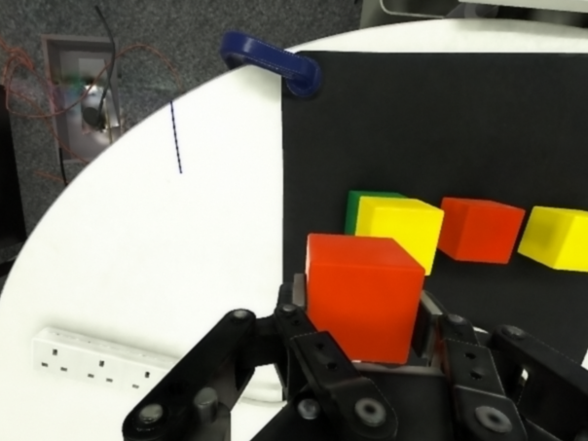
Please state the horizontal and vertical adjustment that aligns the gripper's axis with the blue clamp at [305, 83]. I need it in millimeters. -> It's 27 mm left and 128 mm up in the gripper's frame.
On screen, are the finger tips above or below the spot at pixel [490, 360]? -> In the frame, the finger tips are above the spot at pixel [490, 360].
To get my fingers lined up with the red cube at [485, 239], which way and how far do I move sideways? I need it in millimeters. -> It comes to 135 mm right.
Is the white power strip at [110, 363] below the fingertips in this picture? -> Yes.
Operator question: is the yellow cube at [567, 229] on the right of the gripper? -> yes
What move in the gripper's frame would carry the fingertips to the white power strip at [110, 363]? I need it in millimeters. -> The hand-frame displacement from the fingertips to the white power strip at [110, 363] is 252 mm left, 165 mm down and 132 mm forward.
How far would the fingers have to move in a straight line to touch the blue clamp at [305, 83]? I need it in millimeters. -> 198 mm from the fingertips.
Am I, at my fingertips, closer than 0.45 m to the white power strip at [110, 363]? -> yes
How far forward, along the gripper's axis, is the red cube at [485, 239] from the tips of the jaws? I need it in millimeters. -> About 114 mm along the axis.
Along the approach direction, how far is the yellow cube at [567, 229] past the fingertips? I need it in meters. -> 0.119 m from the fingertips.
